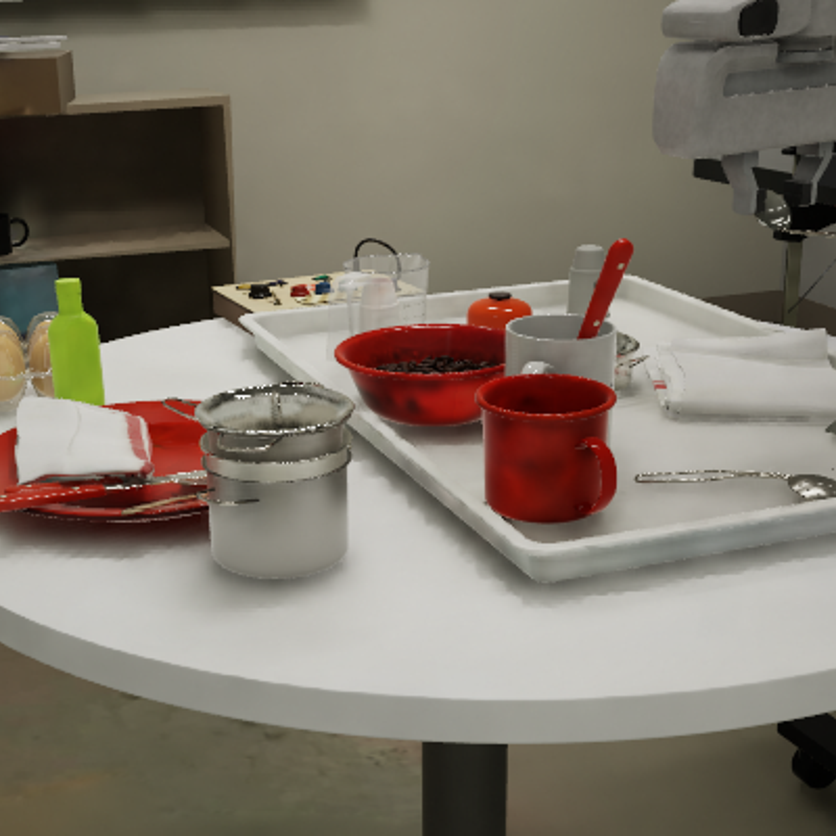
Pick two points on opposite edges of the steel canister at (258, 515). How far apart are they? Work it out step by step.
Physical size ≈ 8.8 cm
Opposite edges: (209, 519), (348, 509)
Size in the image = √((348 − 209)² + (519 − 509)²) = 139 px
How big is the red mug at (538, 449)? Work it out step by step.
Physical size ≈ 8.7 cm
Opposite edges: (482, 449), (609, 449)
Size in the image = 609 − 482 = 127 px
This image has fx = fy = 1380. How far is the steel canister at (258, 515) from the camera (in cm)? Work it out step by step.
Depth = focal length × physical size / size in the image = 1380 × 8.8 / 139 = 87.4 cm
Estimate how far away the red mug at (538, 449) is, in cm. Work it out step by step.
Depth = focal length × physical size / size in the image = 1380 × 8.7 / 127 = 94.5 cm
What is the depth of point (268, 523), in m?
0.84
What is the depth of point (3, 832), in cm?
187.2
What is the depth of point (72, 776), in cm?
199.8
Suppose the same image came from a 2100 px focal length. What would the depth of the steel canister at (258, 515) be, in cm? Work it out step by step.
Depth = focal length × physical size / size in the image = 2100 × 8.8 / 139 = 132.9 cm
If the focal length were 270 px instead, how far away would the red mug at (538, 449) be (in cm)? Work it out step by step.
Depth = focal length × physical size / size in the image = 270 × 8.7 / 127 = 18.5 cm
